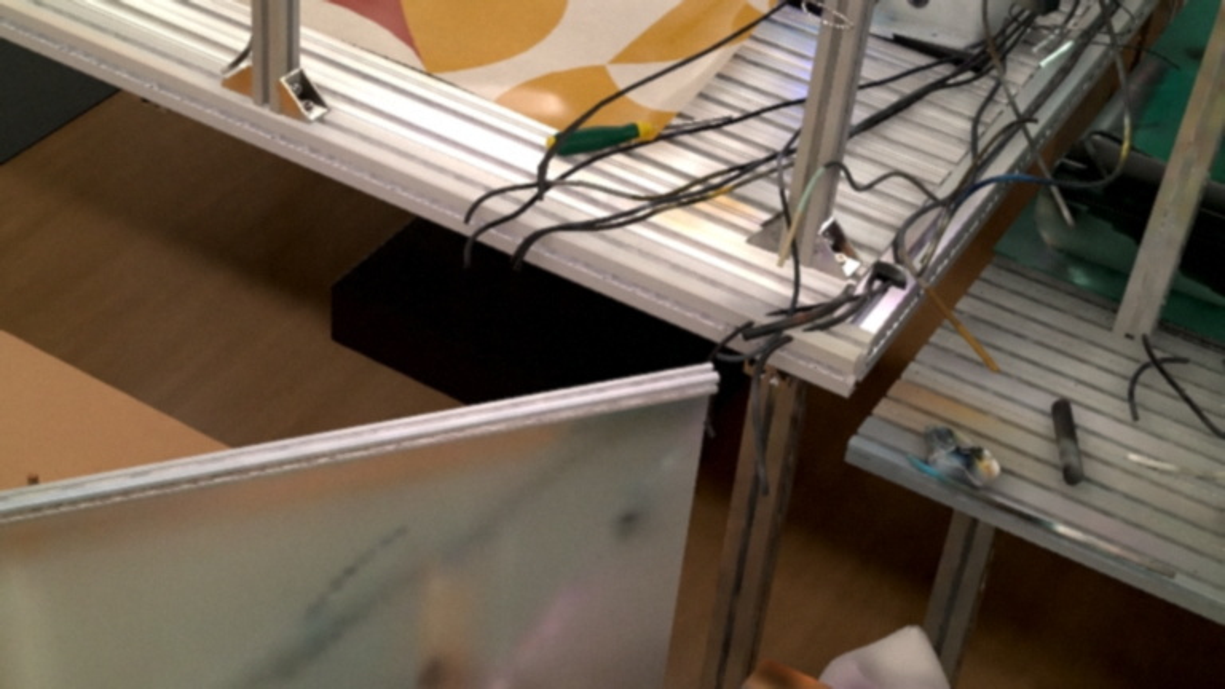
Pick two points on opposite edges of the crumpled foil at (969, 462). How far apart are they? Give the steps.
True size ≈ 6.2 cm
Endpoints: (923, 439), (996, 476)
Apparent size = sqrt((996 - 923)^2 + (476 - 439)^2) = 82 px
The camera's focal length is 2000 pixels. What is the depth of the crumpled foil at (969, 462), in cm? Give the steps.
Depth = focal length * true size / apparent size = 2000 * 6.2 / 82 = 151.2 cm
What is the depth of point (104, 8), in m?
1.829
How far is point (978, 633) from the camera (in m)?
2.334
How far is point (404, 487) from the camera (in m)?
1.513
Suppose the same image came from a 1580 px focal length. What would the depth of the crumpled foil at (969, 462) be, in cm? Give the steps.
Depth = focal length * true size / apparent size = 1580 * 6.2 / 82 = 119.5 cm
